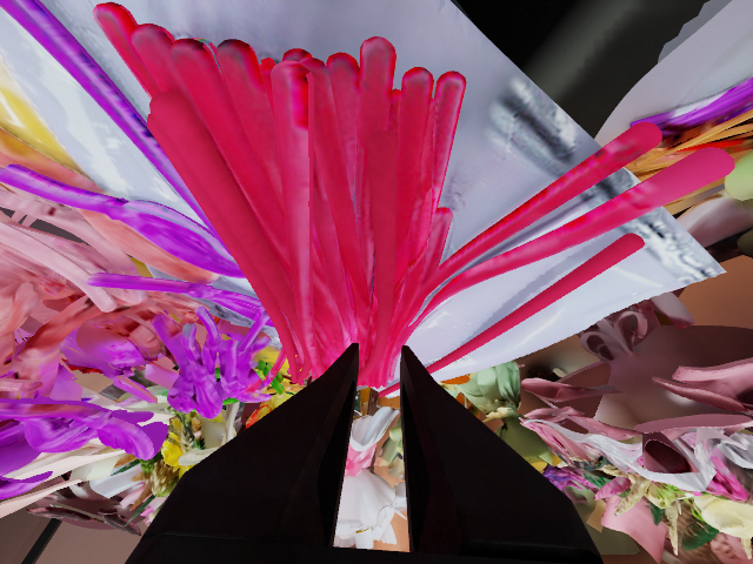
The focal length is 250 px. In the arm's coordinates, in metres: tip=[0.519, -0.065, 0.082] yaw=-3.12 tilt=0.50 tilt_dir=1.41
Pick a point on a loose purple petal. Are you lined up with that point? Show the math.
Loose purple petal: pixel (206, 246)
Where the gripper would land: (384, 322)
Error right in the picture ≈ -0.104 m
Error up in the picture ≈ 0.010 m
Picture right, in the arm's axes = (cos(yaw), sin(yaw)) = (cos(-3.12), sin(-3.12)) = (-1.000, -0.022)
Picture up, in the arm's axes = (-sin(yaw), cos(yaw)) = (0.022, -1.000)
Move = error right × picture right + error up × picture up = -0.104 × (-1.000, -0.022) + 0.010 × (0.022, -1.000) = (0.104, -0.008) m
Goal = tip + move = (0.519, -0.065) + (0.104, -0.008) = (0.623, -0.073) m
Distance to move = √(0.104² + (-0.008)²) = 0.104 m
Lined up (within 0.02 m)? 0.104 ≥ 0.02, so no
